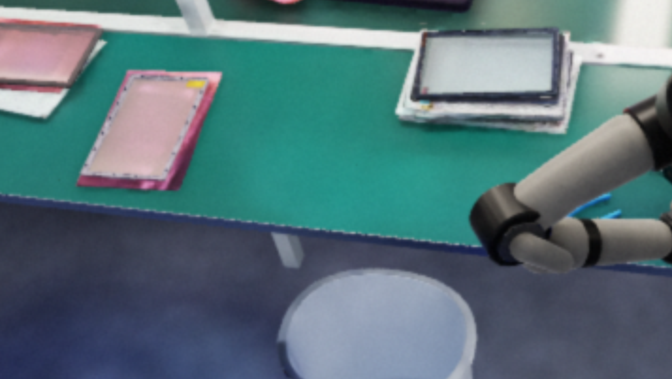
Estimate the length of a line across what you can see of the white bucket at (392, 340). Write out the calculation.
Physical size ~ 34.6 cm
Edges: (286, 376), (472, 376)
Size in pixels = 472 - 286 = 186 px
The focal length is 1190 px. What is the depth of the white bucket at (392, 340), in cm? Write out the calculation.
Distance from the camera = focal length * physical size / size in pixels = 1190 * 34.6 / 186 = 221.4 cm
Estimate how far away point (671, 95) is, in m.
1.368
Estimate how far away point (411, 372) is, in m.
2.506
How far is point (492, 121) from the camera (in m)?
2.023
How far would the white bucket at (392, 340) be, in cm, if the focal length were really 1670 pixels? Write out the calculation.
Distance from the camera = focal length * physical size / size in pixels = 1670 * 34.6 / 186 = 310.7 cm
